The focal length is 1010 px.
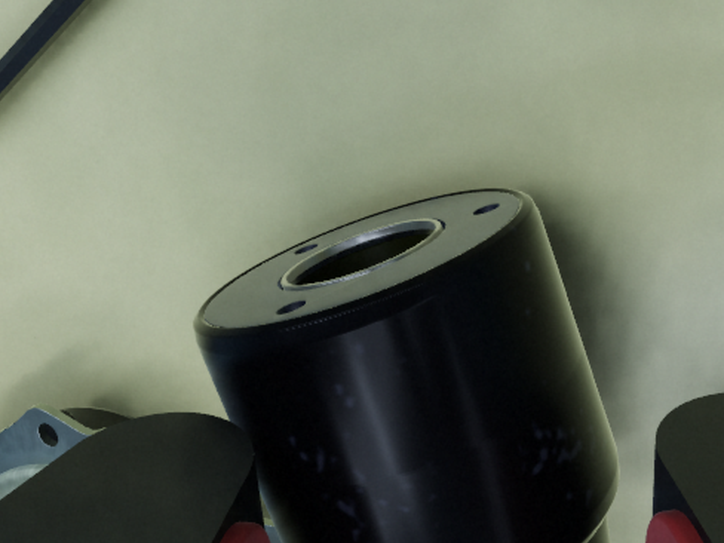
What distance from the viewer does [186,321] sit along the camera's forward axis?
201 millimetres

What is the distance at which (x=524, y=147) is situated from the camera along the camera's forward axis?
0.157 m

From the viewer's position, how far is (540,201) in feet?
0.522

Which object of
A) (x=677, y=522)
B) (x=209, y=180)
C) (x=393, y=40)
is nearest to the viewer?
(x=677, y=522)

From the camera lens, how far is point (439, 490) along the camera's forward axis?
12.6 centimetres

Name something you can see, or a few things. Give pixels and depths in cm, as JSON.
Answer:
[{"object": "black solenoid", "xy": [479, 380], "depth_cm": 12.5}]

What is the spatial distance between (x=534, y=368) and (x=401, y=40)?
0.060 meters

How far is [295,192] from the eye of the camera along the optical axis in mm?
178

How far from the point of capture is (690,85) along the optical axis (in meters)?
0.142

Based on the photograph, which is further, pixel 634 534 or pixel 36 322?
pixel 36 322

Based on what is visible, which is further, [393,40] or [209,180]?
[209,180]

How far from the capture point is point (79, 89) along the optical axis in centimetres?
19.0

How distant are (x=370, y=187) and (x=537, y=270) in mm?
47

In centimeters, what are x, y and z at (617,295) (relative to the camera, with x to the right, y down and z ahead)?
(4.1, 0.4, 15.9)

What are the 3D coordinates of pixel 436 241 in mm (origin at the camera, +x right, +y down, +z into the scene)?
(10, -4, 136)

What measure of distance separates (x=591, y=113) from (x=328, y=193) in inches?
1.92

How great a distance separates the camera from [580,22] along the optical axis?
0.146m

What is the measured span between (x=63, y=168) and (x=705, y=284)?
12.2 centimetres
